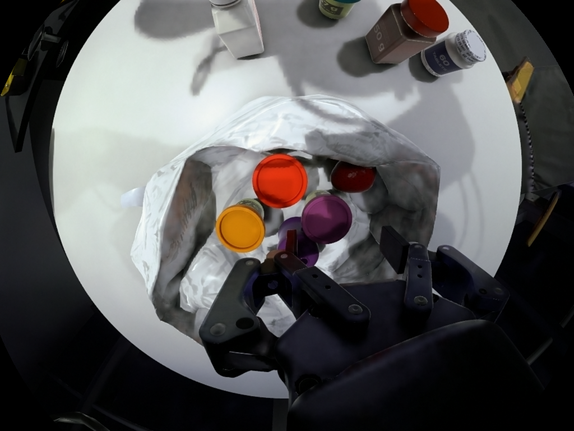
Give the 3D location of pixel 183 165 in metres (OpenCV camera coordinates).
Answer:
(-0.087, -0.042, 0.162)

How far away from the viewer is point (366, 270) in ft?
0.802

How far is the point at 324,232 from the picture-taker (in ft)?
0.698

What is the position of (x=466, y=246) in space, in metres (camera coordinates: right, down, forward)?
(0.315, 0.054, 0.282)

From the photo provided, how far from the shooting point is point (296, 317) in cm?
10.2

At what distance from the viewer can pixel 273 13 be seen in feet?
0.582

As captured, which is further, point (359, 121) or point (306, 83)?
point (306, 83)

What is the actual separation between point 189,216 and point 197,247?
6.0cm

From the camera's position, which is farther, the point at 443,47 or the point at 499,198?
the point at 499,198

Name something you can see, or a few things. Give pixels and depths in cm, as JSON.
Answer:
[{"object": "brown bottle", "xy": [395, 41], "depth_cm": 13.5}, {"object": "white bottle", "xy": [244, 32], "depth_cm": 14.1}]

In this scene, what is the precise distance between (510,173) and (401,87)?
11.20 inches

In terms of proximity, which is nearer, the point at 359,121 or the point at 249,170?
the point at 359,121

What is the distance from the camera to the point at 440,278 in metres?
0.106

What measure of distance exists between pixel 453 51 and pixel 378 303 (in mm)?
262

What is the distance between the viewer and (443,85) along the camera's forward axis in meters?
0.199

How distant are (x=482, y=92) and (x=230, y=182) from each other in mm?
401

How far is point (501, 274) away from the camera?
1.940 ft

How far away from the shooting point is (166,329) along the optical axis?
13.88 inches
